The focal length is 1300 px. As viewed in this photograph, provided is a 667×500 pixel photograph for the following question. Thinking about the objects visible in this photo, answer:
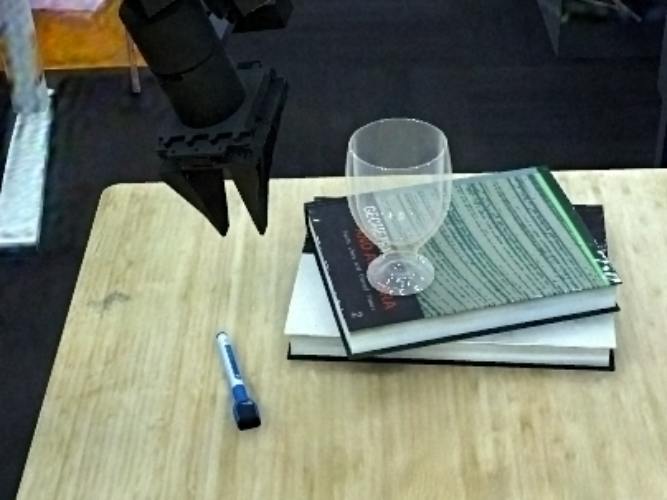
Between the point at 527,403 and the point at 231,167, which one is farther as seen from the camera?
the point at 527,403

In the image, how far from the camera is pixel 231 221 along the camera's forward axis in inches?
51.34

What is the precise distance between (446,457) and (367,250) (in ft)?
0.697

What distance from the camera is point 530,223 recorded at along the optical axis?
1.172m

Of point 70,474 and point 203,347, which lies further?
point 203,347

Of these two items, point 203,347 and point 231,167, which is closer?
point 231,167

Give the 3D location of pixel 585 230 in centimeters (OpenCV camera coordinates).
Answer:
(22.6, -1.8, 115.9)

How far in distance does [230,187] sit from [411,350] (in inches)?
13.05

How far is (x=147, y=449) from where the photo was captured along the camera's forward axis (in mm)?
1055

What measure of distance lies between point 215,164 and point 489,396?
12.00 inches

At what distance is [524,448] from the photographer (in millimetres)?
1034

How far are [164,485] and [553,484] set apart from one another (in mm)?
302

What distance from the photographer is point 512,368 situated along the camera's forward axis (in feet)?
3.641

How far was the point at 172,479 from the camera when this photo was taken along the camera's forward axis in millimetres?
1027

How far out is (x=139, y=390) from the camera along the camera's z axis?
111.2cm

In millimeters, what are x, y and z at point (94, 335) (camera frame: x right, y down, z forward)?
(-211, 76, 1172)

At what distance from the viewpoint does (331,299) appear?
3.750 ft

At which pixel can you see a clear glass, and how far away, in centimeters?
(403, 202), 102.0 centimeters
